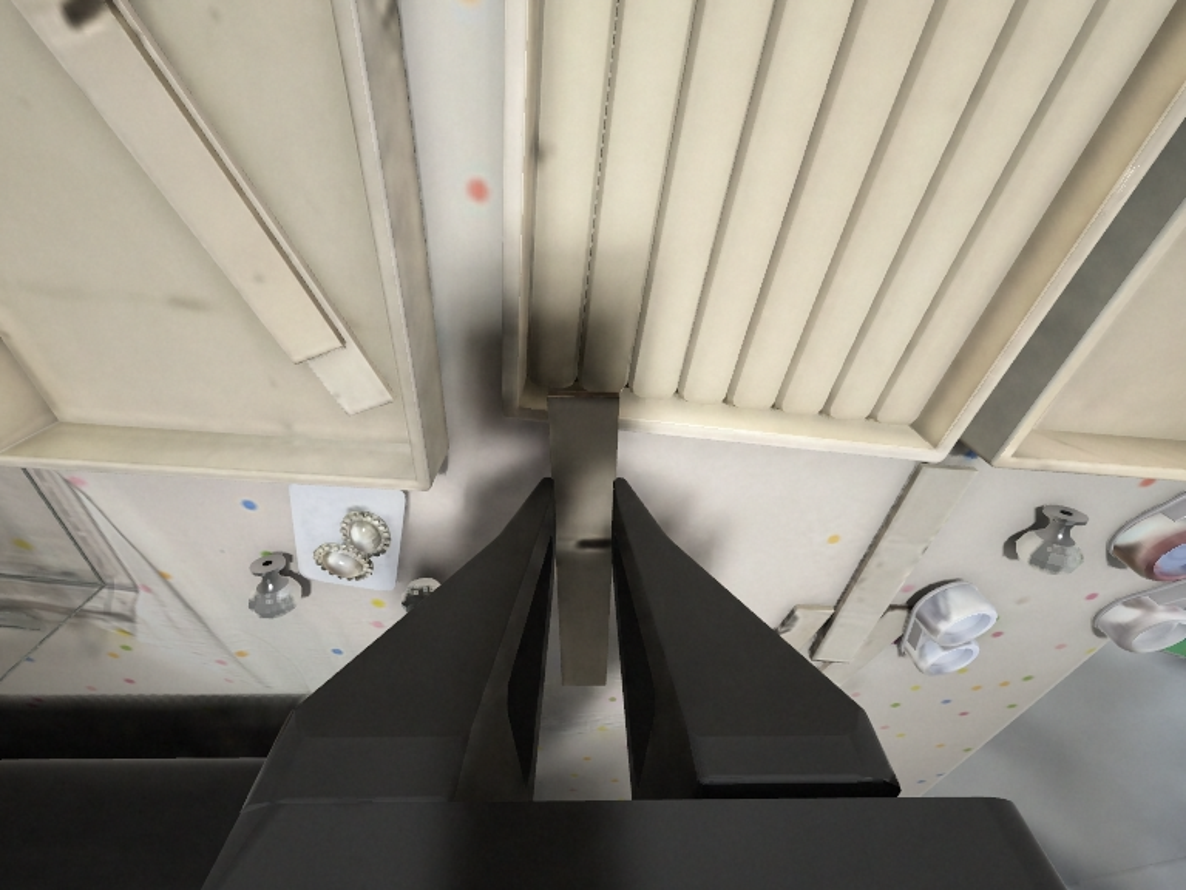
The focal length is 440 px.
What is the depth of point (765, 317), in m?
0.117
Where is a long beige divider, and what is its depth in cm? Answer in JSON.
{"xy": [349, 360], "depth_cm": 12.9}
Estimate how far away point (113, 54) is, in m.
0.089
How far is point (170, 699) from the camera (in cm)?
25.9
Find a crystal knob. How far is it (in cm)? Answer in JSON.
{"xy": [1063, 555], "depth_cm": 16.4}
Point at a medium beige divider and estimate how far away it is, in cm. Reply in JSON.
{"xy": [576, 431], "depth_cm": 10.3}
